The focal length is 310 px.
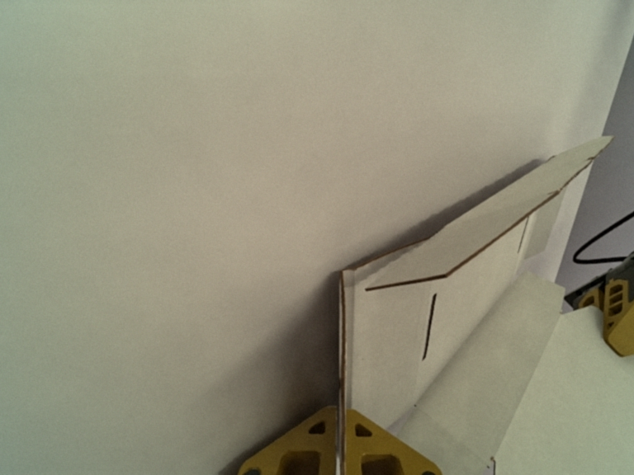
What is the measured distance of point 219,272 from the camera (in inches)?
2.75

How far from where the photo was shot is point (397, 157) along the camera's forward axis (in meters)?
0.104

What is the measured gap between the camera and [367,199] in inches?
3.90

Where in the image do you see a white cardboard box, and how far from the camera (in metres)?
(476, 377), 0.169 metres

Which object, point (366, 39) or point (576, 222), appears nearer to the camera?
point (366, 39)

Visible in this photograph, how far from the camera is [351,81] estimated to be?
0.080m

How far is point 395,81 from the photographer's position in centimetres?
9.2

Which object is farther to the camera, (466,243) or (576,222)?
(576,222)

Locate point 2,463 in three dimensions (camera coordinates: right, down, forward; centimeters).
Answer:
(-4.9, 3.6, 5.3)

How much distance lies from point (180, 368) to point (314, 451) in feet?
0.156

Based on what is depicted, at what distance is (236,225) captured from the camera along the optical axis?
7.0 centimetres

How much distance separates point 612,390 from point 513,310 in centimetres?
7.0

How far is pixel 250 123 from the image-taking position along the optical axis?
0.213ft

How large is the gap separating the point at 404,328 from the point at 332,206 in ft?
0.208

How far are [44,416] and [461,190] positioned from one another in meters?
0.159

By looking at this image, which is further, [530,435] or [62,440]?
[530,435]

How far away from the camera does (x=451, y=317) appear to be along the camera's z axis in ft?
0.505

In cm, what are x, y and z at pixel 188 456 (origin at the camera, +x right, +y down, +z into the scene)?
(-3.1, 5.4, 7.9)
